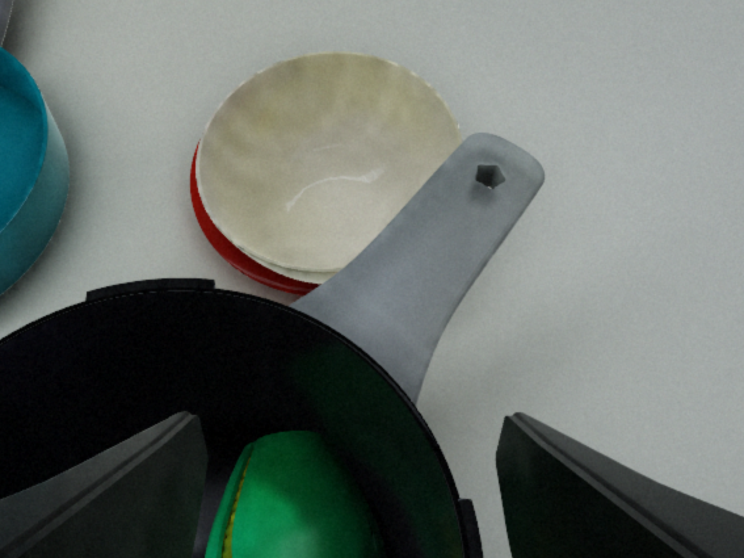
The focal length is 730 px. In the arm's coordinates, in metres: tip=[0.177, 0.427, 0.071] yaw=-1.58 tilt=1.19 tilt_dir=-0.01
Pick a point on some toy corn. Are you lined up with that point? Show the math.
Toy corn: pixel (277, 545)
Spot straight below the gripper: (351, 508)
Gap right in the picture ≈ -0.016 m
Gap up in the picture ≈ -0.009 m
Picture right, in the arm's axes = (cos(yaw), sin(yaw)) = (cos(-1.58), sin(-1.58)) = (-0.009, -1.000)
Picture up, in the arm's axes = (-sin(yaw), cos(yaw)) = (1.000, -0.009)
Move = gap right × picture right + gap up × picture up = -0.016 × (-0.009, -1.000) + (-0.009) × (1.000, -0.009) = (-0.009, 0.016) m
New position = tip + move = (0.177, 0.427) + (-0.009, 0.016) = (0.168, 0.443) m
Length of the move = √((-0.009)² + 0.016²) = 0.018 m
Lined up (within 0.02 m)? 0.018 < 0.02, so yes
